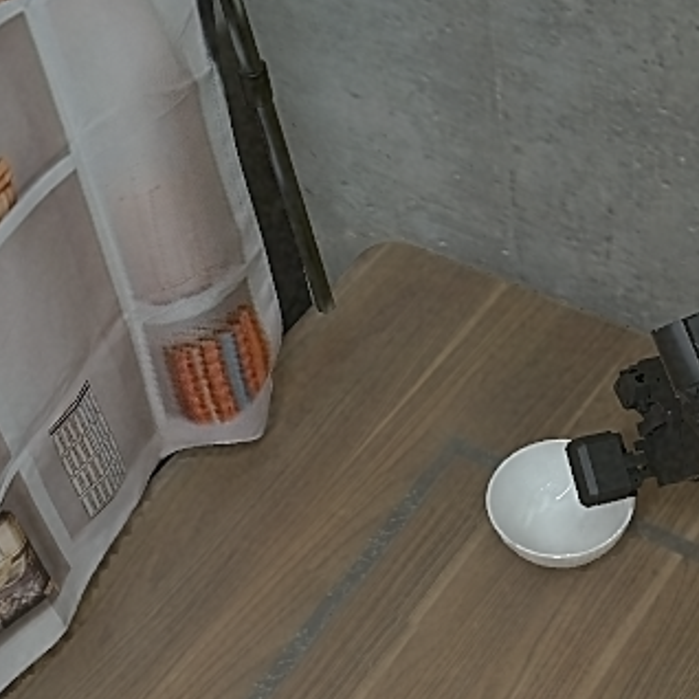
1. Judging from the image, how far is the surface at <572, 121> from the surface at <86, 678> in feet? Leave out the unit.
2.4
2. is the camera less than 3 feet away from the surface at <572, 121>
no
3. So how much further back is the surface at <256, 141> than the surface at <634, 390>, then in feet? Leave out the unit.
1.0
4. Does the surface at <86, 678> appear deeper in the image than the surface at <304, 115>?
no
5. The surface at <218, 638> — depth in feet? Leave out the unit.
4.9
